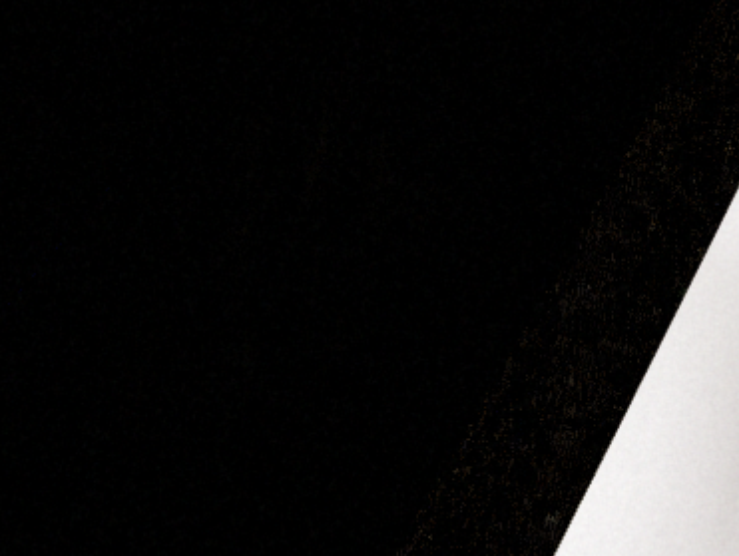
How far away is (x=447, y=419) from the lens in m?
2.165

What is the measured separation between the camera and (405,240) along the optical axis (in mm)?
1743

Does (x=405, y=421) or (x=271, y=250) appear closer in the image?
(x=271, y=250)

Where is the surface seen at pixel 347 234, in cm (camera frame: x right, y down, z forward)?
(-2.7, -5.5, 244.5)

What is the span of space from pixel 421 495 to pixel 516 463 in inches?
21.25

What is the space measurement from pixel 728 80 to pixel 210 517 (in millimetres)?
2114

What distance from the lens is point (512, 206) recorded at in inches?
83.20

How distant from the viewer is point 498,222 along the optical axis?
6.809 feet

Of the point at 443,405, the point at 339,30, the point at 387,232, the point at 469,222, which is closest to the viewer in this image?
the point at 339,30

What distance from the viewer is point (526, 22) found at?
1.896 metres

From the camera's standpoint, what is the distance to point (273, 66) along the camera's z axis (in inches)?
50.61

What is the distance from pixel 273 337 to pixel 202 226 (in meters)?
0.236

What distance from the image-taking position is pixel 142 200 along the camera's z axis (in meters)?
1.153

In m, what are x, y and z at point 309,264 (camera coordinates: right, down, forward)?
(-0.046, -0.011, 1.501)

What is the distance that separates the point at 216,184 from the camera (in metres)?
1.258

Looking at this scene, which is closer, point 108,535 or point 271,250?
point 108,535

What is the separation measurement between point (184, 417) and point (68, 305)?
0.262 meters

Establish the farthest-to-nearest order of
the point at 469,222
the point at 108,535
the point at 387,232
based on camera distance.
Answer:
the point at 469,222 → the point at 387,232 → the point at 108,535

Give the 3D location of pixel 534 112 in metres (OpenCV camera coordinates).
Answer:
(0.173, -0.173, 2.060)

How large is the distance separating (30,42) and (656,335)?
279.9cm

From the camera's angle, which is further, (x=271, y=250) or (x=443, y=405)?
(x=443, y=405)

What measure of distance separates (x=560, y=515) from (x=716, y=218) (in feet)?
2.654

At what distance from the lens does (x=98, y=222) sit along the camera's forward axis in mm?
1104
